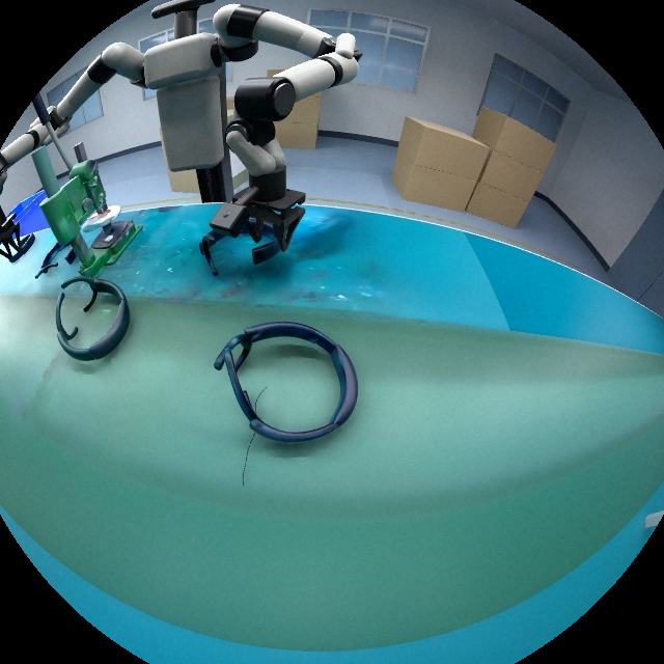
Point <366, 586> and the green hand press located at <73, 206>: how much farther off is the second one? Report lengths in cm. Number only.

10.4

I want the one farther from the camera, point <362, 257> or the dark blue open ring located at <341, 362>.

point <362, 257>

How far away from the viewer does point <534, 479> sit? Report lengths in cm. Number only.

27.9

